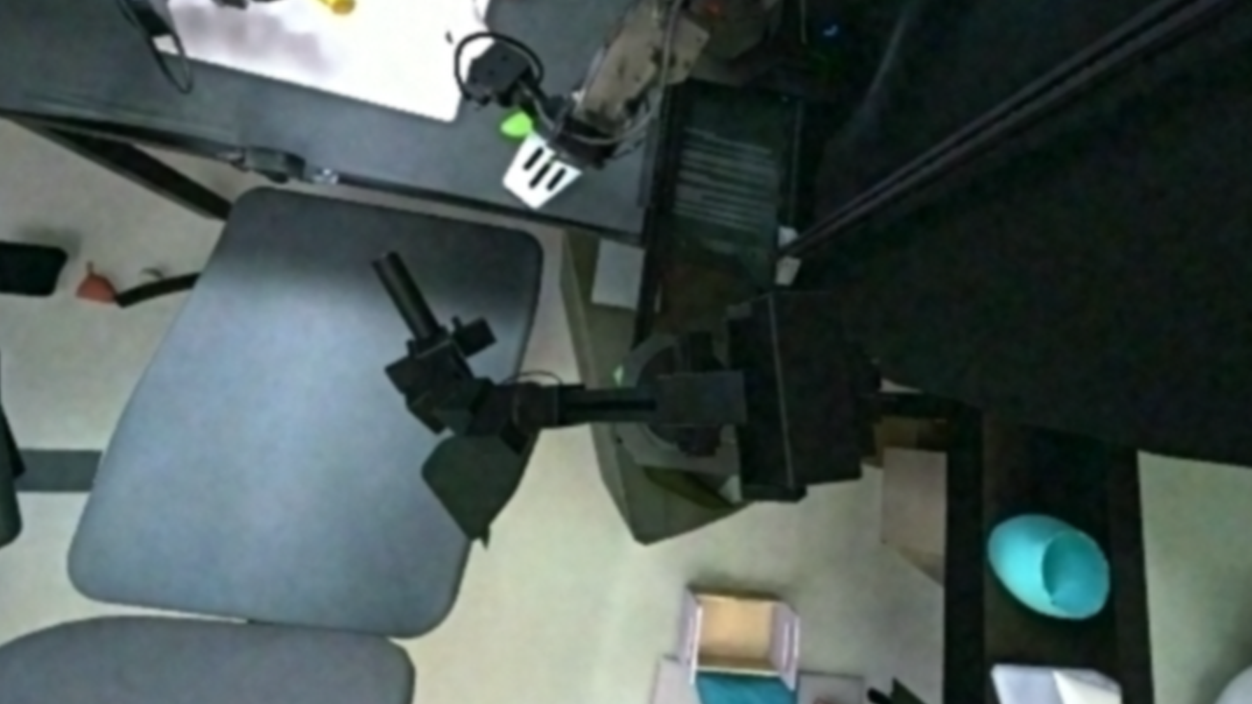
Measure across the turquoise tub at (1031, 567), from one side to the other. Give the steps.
True size ≈ 10.3 cm
Opposite edges: (1028, 605), (1069, 524)
Apparent size = √((1069 - 1028)² + (605 - 524)²) = 91 px
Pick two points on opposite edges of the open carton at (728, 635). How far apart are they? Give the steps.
True size ≈ 27.3 cm
Opposite edges: (678, 632), (797, 640)
Apparent size = √((797 - 678)² + (640 - 632)²) = 119 px
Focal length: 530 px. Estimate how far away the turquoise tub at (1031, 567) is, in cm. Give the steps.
Depth = focal length × true size / apparent size = 530 × 10.3 / 91 = 60.0 cm
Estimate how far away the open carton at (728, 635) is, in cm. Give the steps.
Depth = focal length × true size / apparent size = 530 × 27.3 / 119 = 121.6 cm
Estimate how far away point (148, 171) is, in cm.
105.0
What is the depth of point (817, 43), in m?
0.692
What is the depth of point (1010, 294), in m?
0.413
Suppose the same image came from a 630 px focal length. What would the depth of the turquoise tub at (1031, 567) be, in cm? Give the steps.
Depth = focal length × true size / apparent size = 630 × 10.3 / 91 = 71.3 cm
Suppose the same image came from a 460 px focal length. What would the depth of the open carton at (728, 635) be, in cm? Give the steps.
Depth = focal length × true size / apparent size = 460 × 27.3 / 119 = 105.5 cm
